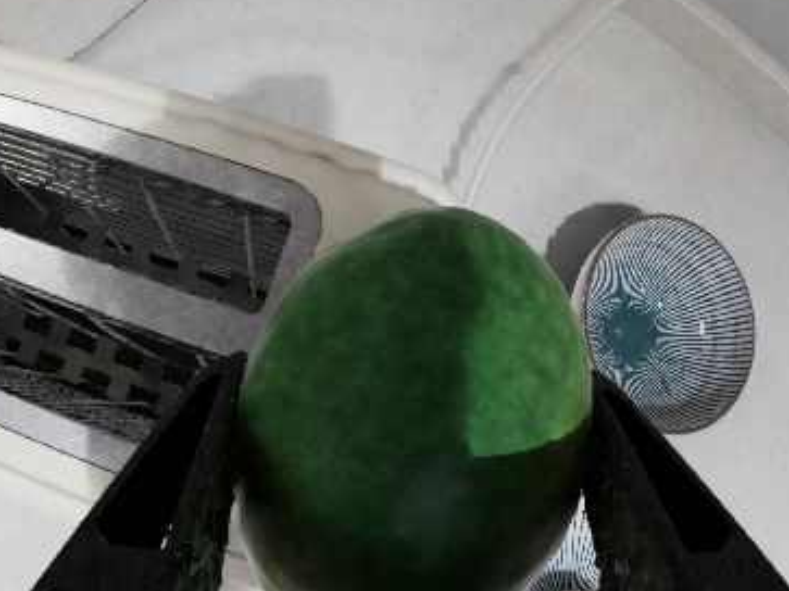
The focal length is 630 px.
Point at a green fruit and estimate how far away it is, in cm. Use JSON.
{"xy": [418, 368], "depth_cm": 8.3}
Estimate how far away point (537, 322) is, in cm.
8.9
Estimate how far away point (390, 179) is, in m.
0.175
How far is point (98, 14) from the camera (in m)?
0.336
